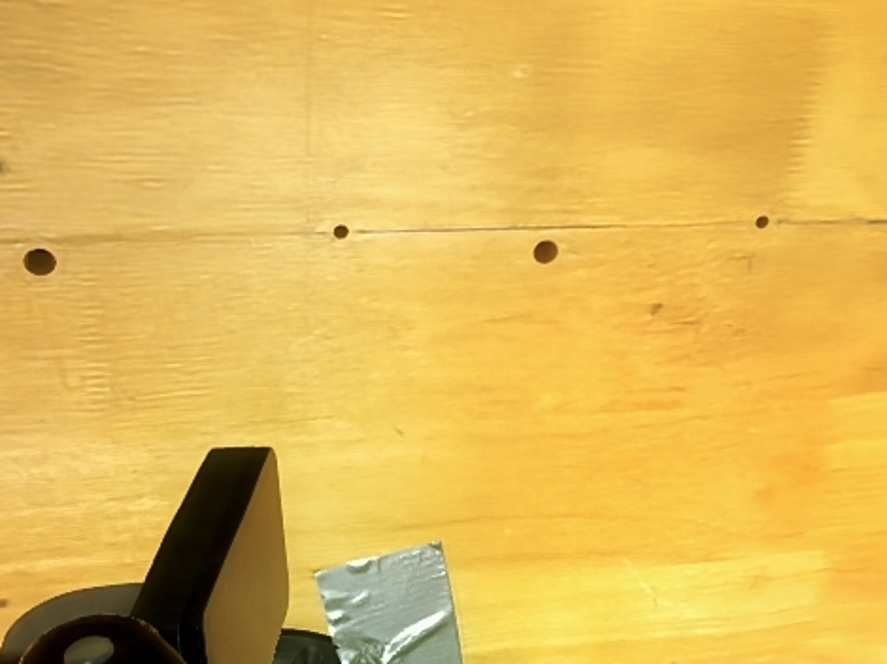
Operator: fingers to pixel (276, 31) how far
A) 48cm
B) 28cm
C) 84cm
Robot: B
Operator: how far ahead along the gripper direction is pixel (242, 383)
A) 27cm
B) 53cm
Robot: A
Operator: lateral offset of pixel (8, 353) from the gripper fingers?
A) 19cm to the right
B) 19cm to the left
Robot: B
Operator: gripper has to go right for pixel (242, 383)?
A) Yes
B) No
Robot: B
Operator: Would the hand remain short of pixel (8, 353) following a 10cm forward move along its axis?
A) No
B) Yes
Robot: B
